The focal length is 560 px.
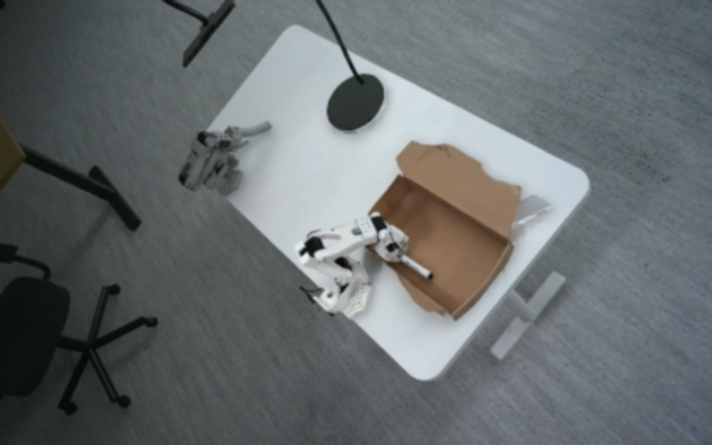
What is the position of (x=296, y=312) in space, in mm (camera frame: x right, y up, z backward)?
(-241, -366, -2274)

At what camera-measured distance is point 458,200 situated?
1.194 m

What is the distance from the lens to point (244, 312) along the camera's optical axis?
240.7cm

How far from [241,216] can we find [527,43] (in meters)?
1.459

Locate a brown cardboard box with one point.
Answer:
[433,189]

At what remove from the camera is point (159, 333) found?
2.607 metres

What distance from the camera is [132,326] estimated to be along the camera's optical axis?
2.568 meters

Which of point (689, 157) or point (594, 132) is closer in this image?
point (689, 157)

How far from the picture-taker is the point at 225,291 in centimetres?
250.1

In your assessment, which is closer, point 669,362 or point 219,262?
point 669,362

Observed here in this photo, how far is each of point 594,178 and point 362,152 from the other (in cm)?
90.5

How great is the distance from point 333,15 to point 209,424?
6.606 ft

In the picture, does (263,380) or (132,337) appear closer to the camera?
(263,380)

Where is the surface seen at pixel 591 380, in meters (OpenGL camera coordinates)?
(0.707, -0.473, -1.669)

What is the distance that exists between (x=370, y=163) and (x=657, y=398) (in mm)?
1052

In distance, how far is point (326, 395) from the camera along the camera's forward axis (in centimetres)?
207.4

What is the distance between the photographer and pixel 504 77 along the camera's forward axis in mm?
2204

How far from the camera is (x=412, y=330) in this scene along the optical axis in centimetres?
120.1
